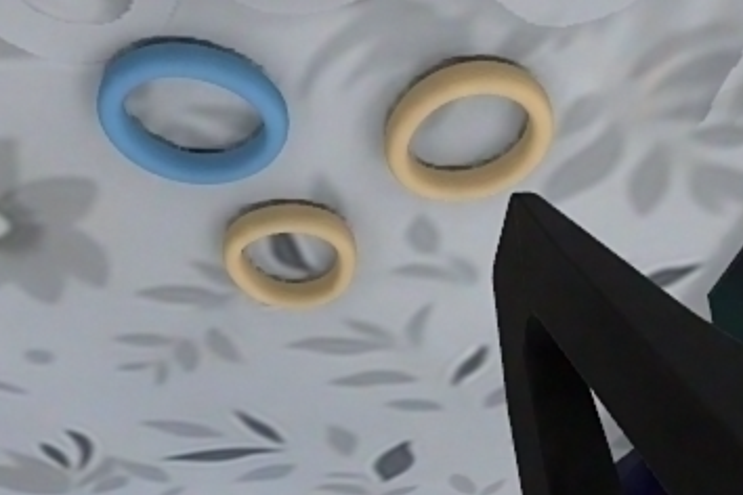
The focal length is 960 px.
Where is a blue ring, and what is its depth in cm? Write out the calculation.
Location: (202, 170)
Endpoints: (98, 90), (287, 138)
Apparent size = sqrt((287 - 98)**2 + (138 - 90)**2) = 195 px
Real size ~ 4.1 cm
Depth = focal length * real size / apparent size = 960 * 4.1 / 195 = 20.2 cm
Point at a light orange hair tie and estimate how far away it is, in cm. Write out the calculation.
Location: (458, 87)
Endpoints: (386, 158), (549, 104)
Apparent size = sqrt((549 - 386)**2 + (158 - 104)**2) = 172 px
Real size ~ 3.7 cm
Depth = focal length * real size / apparent size = 960 * 3.7 / 172 = 20.7 cm
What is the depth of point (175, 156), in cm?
21.8
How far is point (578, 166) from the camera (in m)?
0.23
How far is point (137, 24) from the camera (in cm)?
19.4
